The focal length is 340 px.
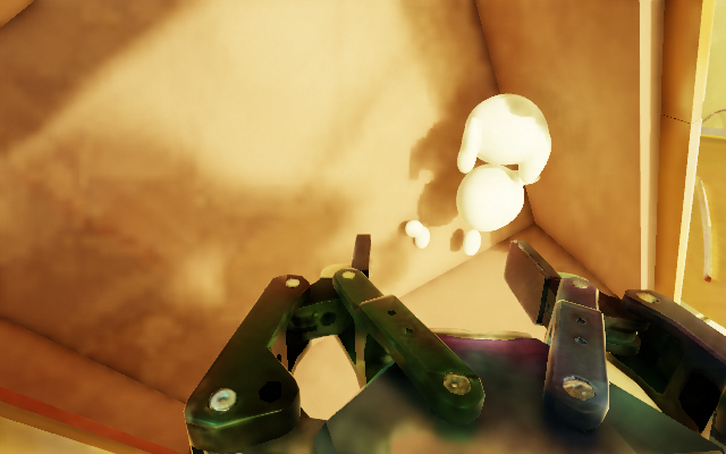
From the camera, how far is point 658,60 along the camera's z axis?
0.123m

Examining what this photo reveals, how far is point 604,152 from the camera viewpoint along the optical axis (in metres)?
0.169

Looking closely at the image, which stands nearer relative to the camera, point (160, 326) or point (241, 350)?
point (241, 350)

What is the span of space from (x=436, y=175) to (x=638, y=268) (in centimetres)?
13.8

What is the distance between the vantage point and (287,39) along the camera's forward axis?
0.194 metres

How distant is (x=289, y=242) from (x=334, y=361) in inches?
5.05

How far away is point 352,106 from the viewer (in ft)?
0.731

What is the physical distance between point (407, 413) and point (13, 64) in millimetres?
247

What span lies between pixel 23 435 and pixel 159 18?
7.41 inches

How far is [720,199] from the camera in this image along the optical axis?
1.250ft

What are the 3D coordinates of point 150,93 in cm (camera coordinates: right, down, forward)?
(-12.1, -7.6, 19.5)

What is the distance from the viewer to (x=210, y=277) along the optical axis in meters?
0.275

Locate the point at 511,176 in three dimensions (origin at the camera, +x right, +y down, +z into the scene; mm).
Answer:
(90, -31, 207)

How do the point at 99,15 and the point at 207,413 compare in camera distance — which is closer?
the point at 207,413

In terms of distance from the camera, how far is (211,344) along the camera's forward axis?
1.040 ft

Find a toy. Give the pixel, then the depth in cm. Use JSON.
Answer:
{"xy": [492, 120], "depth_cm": 18.1}

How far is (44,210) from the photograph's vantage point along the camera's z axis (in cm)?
21.9

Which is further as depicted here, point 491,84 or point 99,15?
point 491,84
